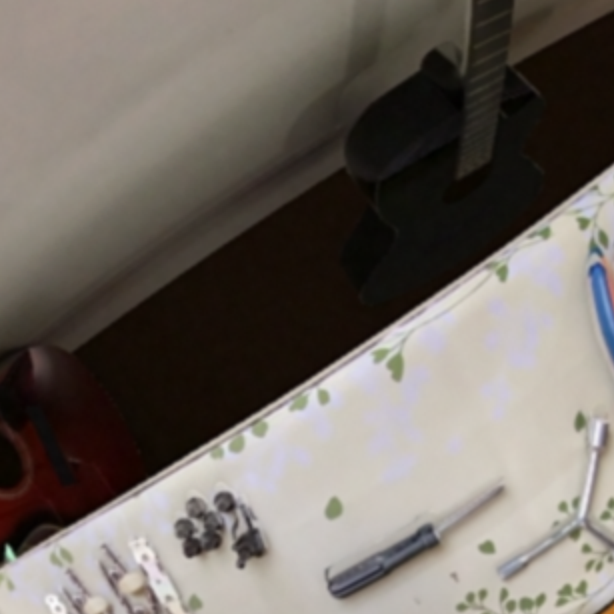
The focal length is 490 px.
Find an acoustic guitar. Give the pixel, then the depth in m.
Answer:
(71, 467), 0.742 m

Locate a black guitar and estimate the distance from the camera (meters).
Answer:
(461, 115), 0.483 meters

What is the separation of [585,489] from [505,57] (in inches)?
15.36

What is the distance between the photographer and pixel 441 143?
0.516 m

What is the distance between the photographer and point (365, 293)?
0.833 meters

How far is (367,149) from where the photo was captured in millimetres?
522

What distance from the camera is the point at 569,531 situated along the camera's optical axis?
289 millimetres

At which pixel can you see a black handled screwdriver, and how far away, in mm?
(381, 563), 286 mm

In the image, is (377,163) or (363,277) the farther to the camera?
(363,277)

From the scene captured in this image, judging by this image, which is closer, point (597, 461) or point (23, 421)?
point (597, 461)

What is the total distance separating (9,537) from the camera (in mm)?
544

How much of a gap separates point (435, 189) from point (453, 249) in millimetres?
287

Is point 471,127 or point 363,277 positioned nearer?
point 471,127

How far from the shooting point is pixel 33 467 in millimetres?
665

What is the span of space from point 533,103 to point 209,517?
577mm

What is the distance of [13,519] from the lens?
570 mm

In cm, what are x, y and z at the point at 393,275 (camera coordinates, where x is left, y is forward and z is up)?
(-14.7, 82.7, 5.4)

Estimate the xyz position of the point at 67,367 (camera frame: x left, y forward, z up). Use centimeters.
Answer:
(47.4, 88.7, -12.0)

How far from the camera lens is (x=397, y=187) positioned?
0.556m

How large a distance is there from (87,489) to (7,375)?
24.1 centimetres
